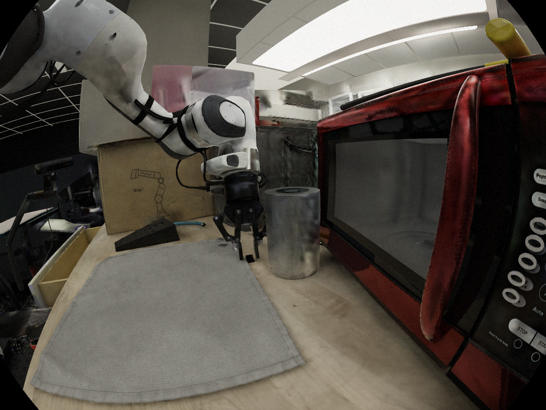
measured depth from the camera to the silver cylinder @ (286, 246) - 13.9 in
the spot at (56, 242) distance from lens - 32.4 in
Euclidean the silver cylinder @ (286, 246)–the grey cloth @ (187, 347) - 8.6 in
